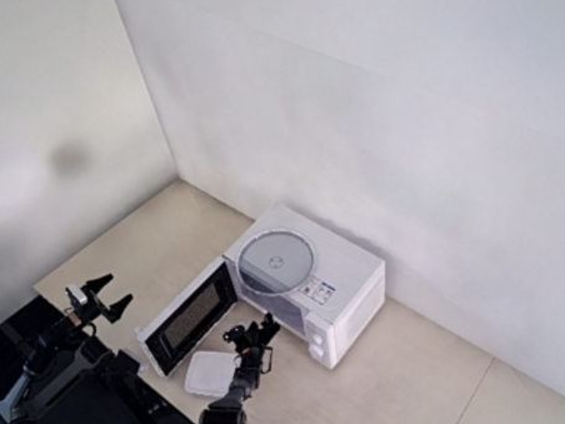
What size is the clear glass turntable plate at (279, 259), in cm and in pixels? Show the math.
Real size: about 24.3 cm
Edge pixels: (236, 262), (315, 262)
Apparent size = 315 - 236 = 79 px
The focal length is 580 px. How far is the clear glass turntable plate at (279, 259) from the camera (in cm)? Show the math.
Depth = focal length * real size / apparent size = 580 * 24.3 / 79 = 178.4 cm
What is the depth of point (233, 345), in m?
1.90
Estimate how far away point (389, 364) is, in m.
1.80
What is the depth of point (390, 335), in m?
1.86
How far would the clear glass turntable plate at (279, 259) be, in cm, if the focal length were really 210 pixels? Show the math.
Depth = focal length * real size / apparent size = 210 * 24.3 / 79 = 64.6 cm
